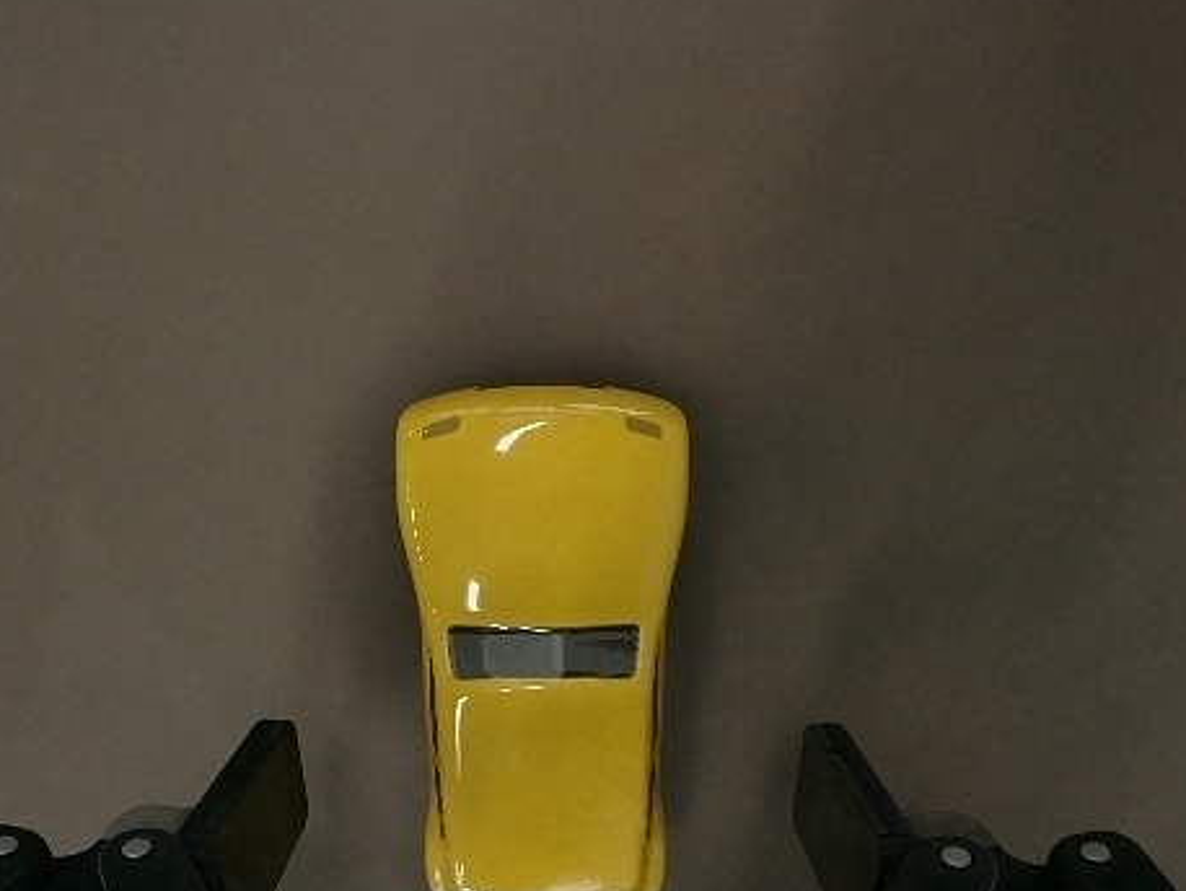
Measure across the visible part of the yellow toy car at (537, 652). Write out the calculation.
True size ≈ 3.8 cm
Opposite edges: (422, 652), (664, 652)
Size in pixels = 664 - 422 = 242 px
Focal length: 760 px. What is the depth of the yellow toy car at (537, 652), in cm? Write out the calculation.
Depth = focal length × true size / size in pixels = 760 × 3.8 / 242 = 11.9 cm
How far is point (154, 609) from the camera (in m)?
0.14
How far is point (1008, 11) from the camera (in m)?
0.13
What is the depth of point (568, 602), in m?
0.11
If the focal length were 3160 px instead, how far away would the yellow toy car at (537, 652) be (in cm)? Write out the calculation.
Depth = focal length × true size / size in pixels = 3160 × 3.8 / 242 = 49.6 cm
